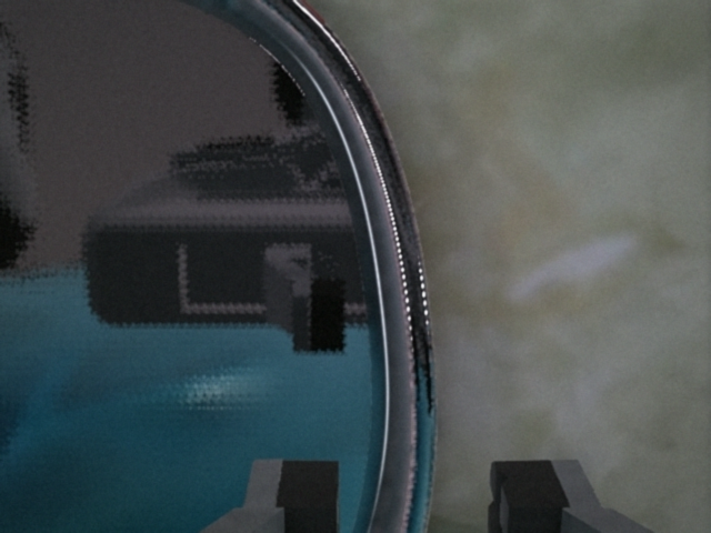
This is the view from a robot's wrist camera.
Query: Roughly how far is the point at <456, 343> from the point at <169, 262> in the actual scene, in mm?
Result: About 65 mm, straight-line.
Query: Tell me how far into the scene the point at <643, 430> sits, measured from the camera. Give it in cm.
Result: Roughly 19.5 cm.
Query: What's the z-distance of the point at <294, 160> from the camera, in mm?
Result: Maybe 175 mm.
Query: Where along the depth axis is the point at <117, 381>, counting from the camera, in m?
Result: 0.189 m or so.
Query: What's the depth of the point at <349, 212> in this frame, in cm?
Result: The depth is 17.8 cm.
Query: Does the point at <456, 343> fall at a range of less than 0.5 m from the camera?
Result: Yes.
